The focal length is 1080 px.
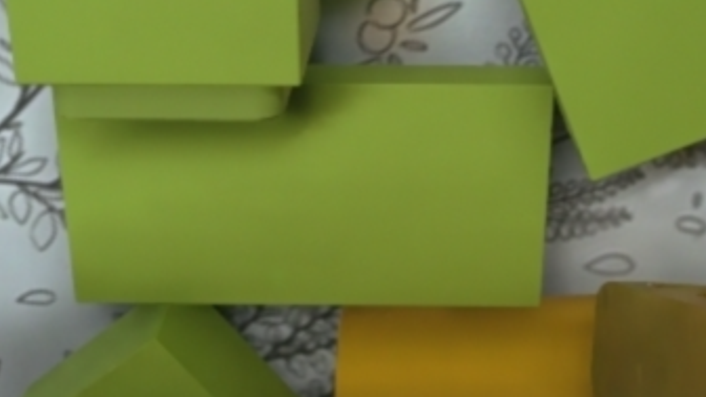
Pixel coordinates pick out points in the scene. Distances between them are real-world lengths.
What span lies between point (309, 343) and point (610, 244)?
4.8 centimetres

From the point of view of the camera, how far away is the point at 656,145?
12.8 cm

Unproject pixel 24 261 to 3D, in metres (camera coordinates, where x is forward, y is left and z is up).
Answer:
(0.164, 0.049, -0.009)

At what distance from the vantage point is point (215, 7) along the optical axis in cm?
11.6

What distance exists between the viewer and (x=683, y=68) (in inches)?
4.88

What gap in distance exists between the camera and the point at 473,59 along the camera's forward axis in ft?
0.491

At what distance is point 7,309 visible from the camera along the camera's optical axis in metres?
0.168

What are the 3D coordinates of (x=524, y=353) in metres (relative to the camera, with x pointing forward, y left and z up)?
(0.146, -0.023, -0.021)

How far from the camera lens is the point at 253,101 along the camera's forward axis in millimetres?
122

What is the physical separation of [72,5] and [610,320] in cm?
6.8

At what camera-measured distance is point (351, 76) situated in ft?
0.457

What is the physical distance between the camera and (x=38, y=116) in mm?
155

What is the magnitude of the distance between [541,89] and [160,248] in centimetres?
5.5

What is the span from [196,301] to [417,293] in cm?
3.0

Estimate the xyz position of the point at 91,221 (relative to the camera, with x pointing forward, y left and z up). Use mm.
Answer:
(145, 35, -3)

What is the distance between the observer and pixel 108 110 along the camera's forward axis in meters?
0.123
